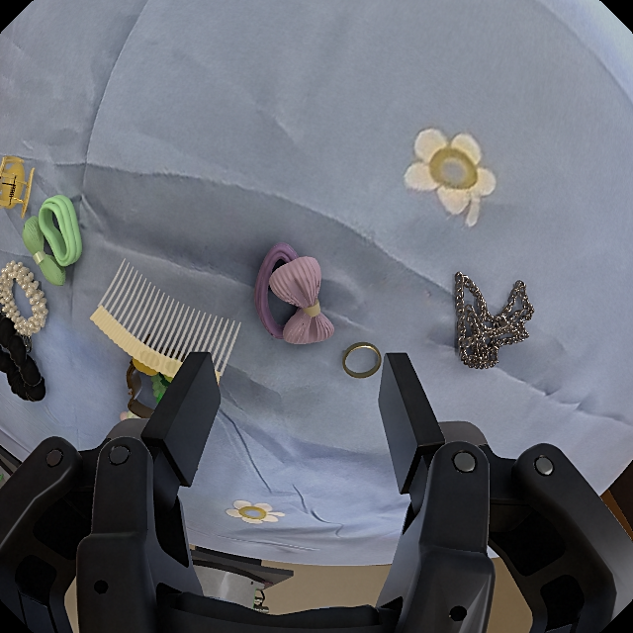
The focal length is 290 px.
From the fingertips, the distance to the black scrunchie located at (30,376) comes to 0.228 metres.
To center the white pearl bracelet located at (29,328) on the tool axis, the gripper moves 0.205 metres left and 0.012 metres down.
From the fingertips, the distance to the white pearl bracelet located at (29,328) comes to 0.211 metres.
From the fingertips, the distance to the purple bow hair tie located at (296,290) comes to 0.045 metres.
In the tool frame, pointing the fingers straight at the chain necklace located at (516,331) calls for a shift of 0.136 metres right and 0.021 metres down.
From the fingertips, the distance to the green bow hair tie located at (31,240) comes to 0.170 metres.
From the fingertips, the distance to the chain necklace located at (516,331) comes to 0.150 metres.
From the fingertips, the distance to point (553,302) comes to 0.181 metres.
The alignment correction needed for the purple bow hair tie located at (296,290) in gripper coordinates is 0.003 metres left and 0.012 metres up.
